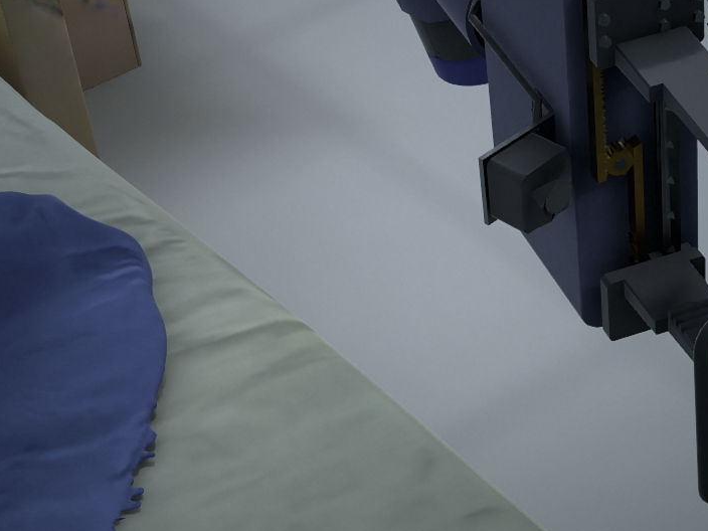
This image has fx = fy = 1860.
* **range to the spot at pixel 137,323:** 119 centimetres.
* **range to the spot at pixel 270,467:** 110 centimetres.
* **range to the spot at pixel 54,114:** 209 centimetres.
